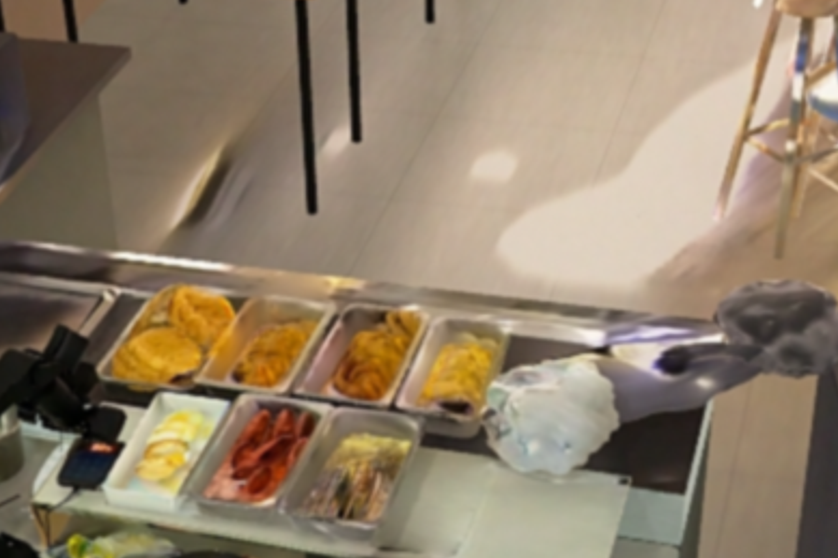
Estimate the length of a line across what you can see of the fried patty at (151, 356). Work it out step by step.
Physical size ≈ 16.2 cm
Edges: (114, 356), (199, 356)
Size in the image = 199 - 114 = 85 px
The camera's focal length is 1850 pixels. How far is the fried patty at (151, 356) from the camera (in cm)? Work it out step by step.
Depth = focal length * physical size / size in the image = 1850 * 16.2 / 85 = 352.6 cm
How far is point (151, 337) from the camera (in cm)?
343.6
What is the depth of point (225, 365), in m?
3.447
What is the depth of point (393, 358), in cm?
344.0
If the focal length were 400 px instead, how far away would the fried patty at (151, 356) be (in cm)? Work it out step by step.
Depth = focal length * physical size / size in the image = 400 * 16.2 / 85 = 76.2 cm
